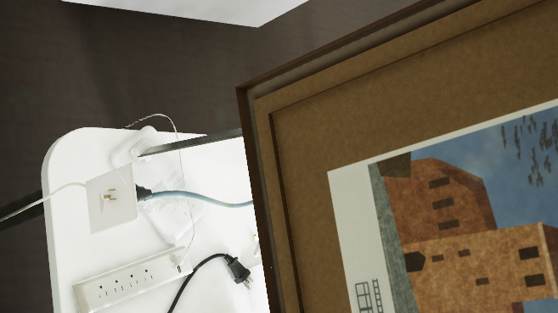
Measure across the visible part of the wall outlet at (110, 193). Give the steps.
True span: about 7.5 cm
Edges: (108, 171), (115, 227)
Apparent span = sqrt((115 - 108)^2 + (227 - 171)^2) = 56 px
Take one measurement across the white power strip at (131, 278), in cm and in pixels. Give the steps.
True span: about 4.9 cm
Edges: (127, 264), (137, 294)
Apparent span = sqrt((137 - 127)^2 + (294 - 264)^2) = 32 px
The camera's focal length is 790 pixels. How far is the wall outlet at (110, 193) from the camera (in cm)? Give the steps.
Distance = focal length * true span / apparent span = 790 * 7.5 / 56 = 105.8 cm
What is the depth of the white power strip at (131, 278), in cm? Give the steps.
Distance = focal length * true span / apparent span = 790 * 4.9 / 32 = 121.0 cm
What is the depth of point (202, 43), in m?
2.55
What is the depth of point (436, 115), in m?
0.70
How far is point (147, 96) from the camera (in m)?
2.33
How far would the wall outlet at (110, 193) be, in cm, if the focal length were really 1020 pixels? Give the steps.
Distance = focal length * true span / apparent span = 1020 * 7.5 / 56 = 136.6 cm
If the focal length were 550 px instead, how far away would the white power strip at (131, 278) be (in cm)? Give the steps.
Distance = focal length * true span / apparent span = 550 * 4.9 / 32 = 84.2 cm
